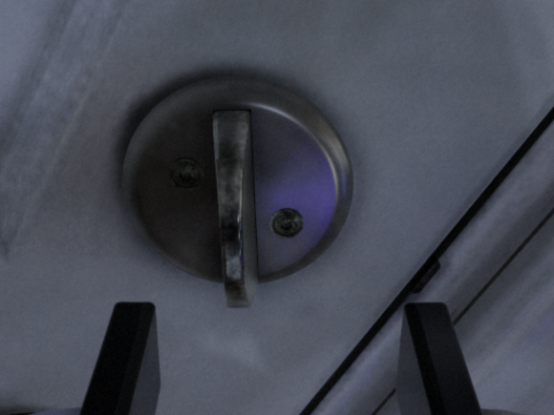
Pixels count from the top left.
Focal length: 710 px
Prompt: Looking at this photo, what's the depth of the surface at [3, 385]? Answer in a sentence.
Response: It's roughly 0.235 m from the lens.

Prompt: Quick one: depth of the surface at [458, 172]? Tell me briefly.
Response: Close to 0.197 m.

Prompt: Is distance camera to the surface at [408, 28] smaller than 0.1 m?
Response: no

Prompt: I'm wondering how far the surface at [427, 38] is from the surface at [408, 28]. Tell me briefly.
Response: About 0.006 m.

